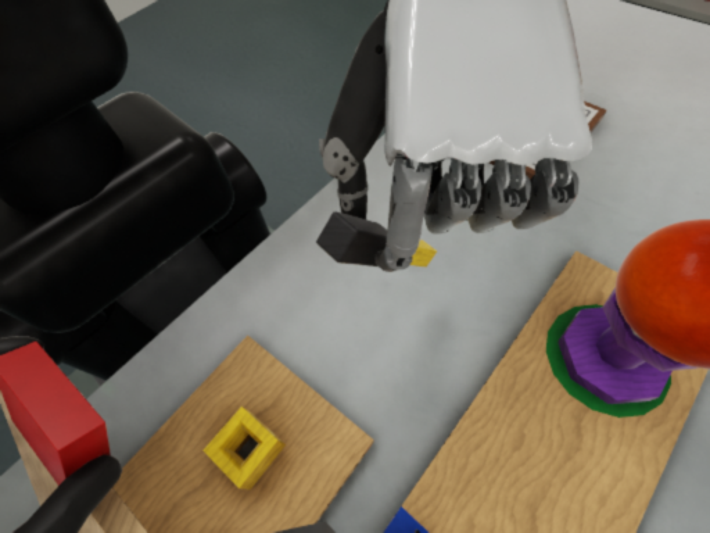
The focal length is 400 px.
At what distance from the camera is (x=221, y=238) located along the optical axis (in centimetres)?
56.4

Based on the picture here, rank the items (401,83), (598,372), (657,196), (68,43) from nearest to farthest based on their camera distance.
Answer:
1. (401,83)
2. (598,372)
3. (68,43)
4. (657,196)

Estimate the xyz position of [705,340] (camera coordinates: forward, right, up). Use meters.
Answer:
(0.175, 0.152, -0.032)

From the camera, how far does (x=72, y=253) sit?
392mm

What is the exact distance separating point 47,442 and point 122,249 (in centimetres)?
36.6

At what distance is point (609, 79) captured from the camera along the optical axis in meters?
0.446

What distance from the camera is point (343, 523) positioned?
0.254 metres

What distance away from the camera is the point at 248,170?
0.543 meters

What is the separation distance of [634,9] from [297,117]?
1159 millimetres

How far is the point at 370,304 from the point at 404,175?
0.189 metres

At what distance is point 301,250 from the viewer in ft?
1.190

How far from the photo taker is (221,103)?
5.162 feet

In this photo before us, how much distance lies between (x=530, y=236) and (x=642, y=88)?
24.4 cm

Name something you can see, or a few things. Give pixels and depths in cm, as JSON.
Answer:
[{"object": "yellow black stick", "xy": [366, 236], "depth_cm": 20.0}]

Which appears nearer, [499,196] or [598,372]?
[499,196]

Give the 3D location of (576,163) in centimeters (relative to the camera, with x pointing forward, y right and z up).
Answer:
(38.9, 21.3, 10.0)

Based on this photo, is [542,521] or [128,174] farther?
[128,174]

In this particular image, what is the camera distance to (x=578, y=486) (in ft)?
0.804
